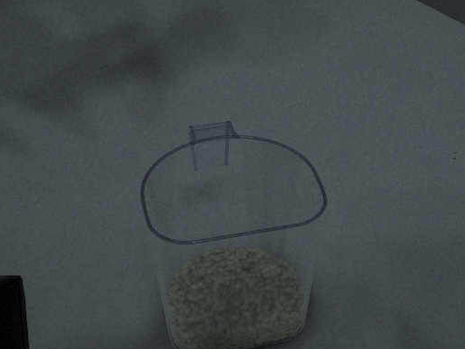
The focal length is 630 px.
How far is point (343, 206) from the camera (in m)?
0.351
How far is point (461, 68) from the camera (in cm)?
47.4
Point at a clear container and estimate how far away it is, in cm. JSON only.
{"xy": [212, 275], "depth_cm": 23.6}
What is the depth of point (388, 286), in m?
0.305
